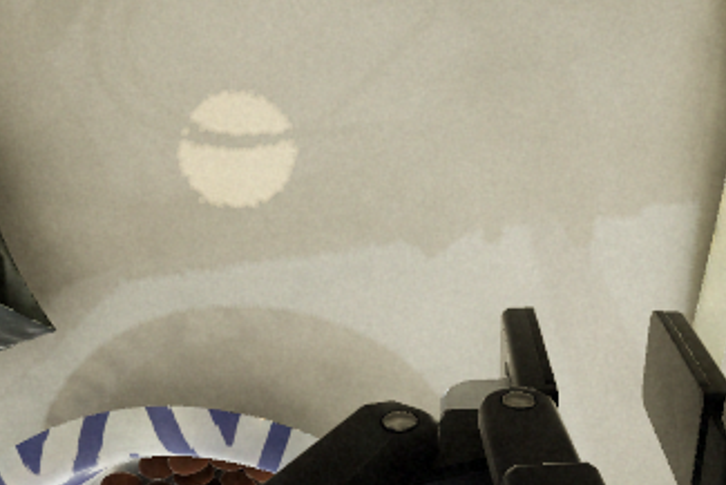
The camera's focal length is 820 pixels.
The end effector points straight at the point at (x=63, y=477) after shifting twelve centimetres left and four centimetres down.
